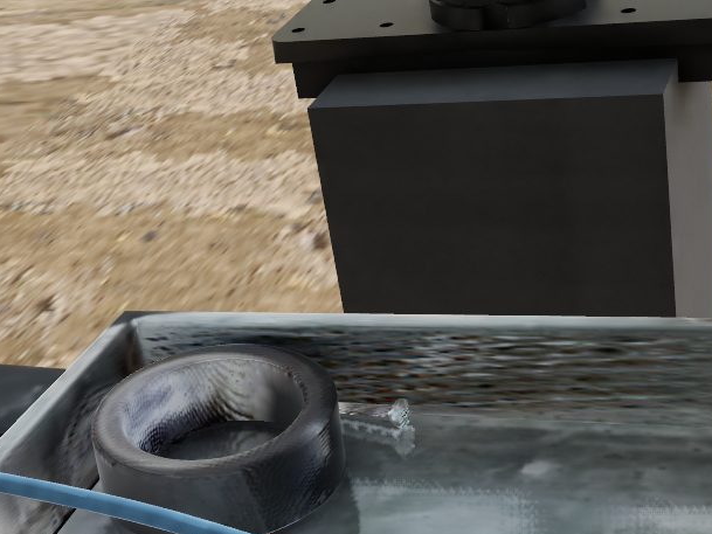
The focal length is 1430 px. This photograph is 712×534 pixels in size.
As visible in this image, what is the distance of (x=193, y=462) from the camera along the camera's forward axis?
31.4 cm

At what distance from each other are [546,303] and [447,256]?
44 millimetres

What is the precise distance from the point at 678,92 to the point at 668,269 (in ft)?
0.226

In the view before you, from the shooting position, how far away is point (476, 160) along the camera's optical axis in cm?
56.5

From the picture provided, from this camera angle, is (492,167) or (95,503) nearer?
(95,503)

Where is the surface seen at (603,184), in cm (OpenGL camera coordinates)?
(9.4, 3.2, -55.3)

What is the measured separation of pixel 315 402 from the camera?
329 mm

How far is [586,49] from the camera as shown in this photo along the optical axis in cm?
57.1

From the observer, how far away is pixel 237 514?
312 millimetres

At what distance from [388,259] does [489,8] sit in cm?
10.9

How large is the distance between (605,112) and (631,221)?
0.149ft

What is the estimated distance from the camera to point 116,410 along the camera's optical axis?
33.8 cm

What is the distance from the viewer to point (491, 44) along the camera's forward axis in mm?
581

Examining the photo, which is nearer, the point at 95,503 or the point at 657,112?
the point at 95,503

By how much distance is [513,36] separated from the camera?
575 mm

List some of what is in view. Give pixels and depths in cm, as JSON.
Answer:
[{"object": "black tape roll", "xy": [202, 388], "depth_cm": 35.6}, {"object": "blue wire", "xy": [147, 513], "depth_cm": 28.7}, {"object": "small screw", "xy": [366, 410], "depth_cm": 35.1}]

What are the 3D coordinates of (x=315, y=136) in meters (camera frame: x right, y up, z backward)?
(-0.017, 0.053, -0.582)

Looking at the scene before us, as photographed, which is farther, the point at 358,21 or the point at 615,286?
the point at 358,21
